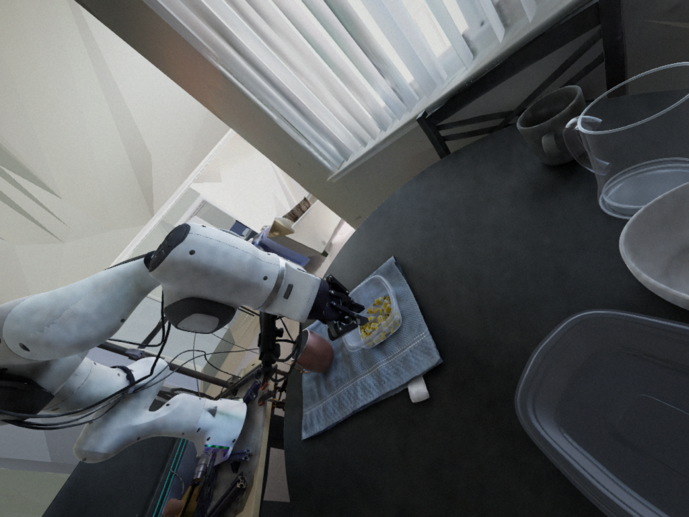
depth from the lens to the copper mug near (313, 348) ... 0.572 meters.
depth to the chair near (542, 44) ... 0.527 meters.
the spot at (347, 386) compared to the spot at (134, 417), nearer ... The spot at (347, 386).
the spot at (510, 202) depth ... 0.475 meters.
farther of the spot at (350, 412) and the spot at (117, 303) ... The spot at (350, 412).
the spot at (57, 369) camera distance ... 0.405 meters.
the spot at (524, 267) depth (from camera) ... 0.382 meters.
